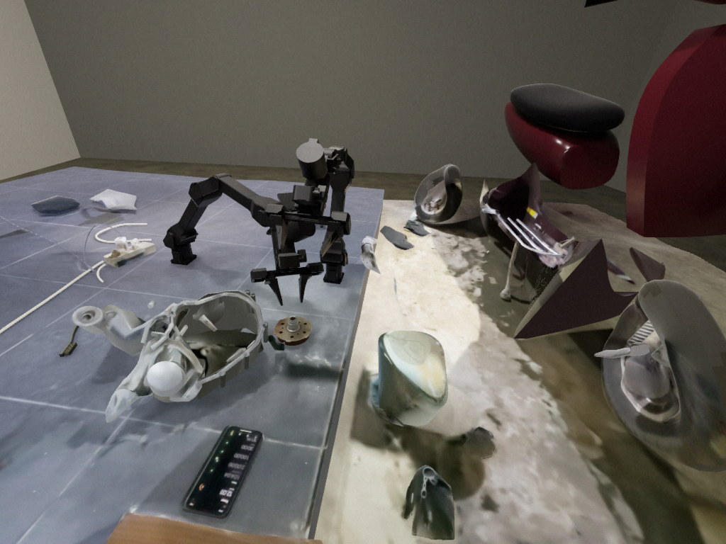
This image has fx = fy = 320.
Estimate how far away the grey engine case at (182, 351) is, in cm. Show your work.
Real size ≈ 19.9 cm
Edge pixels: (170, 304), (195, 396)
Apparent size = √((195 − 170)² + (396 − 304)²) = 95 px
Depth = focal length × real size / apparent size = 320 × 19.9 / 95 = 67.0 cm
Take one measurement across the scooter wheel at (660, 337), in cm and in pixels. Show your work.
Real size ≈ 45.5 cm
Edge pixels: (660, 262), (660, 451)
Apparent size = 451 − 262 = 189 px
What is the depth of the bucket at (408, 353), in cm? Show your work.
Real size ≈ 23.8 cm
Edge pixels: (412, 330), (412, 425)
Apparent size = 425 − 330 = 95 px
Depth = focal length × real size / apparent size = 320 × 23.8 / 95 = 80.2 cm
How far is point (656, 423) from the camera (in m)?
0.744
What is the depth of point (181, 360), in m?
0.631
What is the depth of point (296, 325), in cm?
83.4
